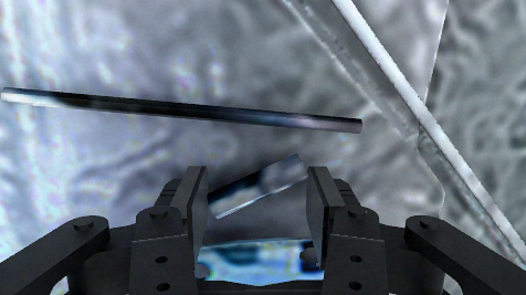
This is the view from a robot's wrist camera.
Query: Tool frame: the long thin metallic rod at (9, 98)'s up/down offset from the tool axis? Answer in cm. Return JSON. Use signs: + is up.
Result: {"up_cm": 3.6}
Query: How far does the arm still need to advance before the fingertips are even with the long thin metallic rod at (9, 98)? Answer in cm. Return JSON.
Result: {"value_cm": 0.6}
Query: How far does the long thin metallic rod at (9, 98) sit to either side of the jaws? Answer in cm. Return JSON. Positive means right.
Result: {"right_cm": -8.9}
